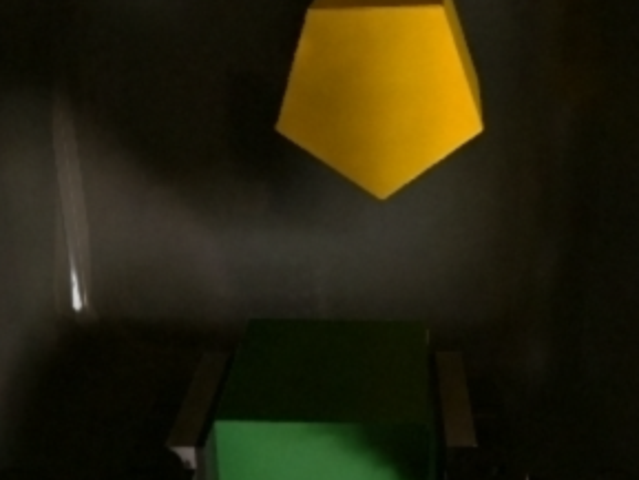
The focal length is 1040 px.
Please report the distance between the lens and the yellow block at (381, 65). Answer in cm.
~19.5 centimetres.
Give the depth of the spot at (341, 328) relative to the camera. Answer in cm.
~20.6 centimetres.
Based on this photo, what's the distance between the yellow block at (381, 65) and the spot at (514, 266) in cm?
~7.7 centimetres.
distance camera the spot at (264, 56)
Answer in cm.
~23.8 centimetres.
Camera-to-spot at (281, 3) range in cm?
~23.3 centimetres.
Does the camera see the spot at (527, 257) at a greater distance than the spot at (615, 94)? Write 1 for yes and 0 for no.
1
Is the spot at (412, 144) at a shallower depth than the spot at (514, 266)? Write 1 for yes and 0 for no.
1
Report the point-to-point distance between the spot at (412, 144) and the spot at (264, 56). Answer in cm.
~5.4 centimetres.
